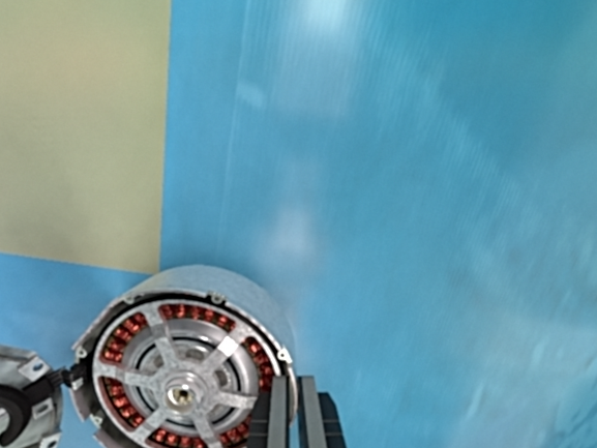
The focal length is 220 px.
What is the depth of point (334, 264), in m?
0.119
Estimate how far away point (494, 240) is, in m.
0.117
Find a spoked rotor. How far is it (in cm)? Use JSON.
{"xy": [197, 389], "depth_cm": 8.9}
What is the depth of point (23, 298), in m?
0.124
